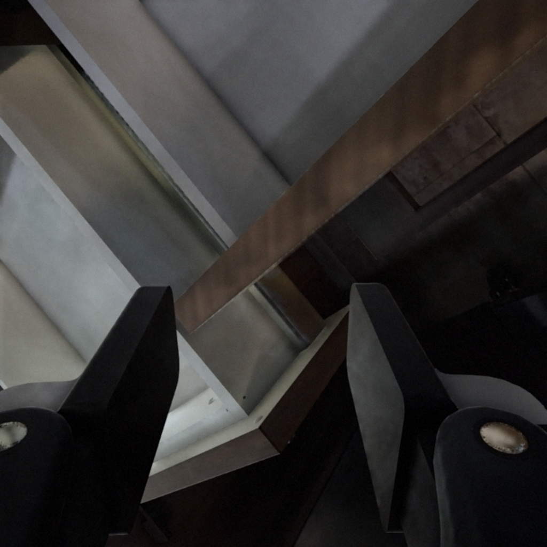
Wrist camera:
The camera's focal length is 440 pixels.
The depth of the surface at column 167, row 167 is 256 mm.
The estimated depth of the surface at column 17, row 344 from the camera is 514 mm.
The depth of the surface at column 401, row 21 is 232 mm.
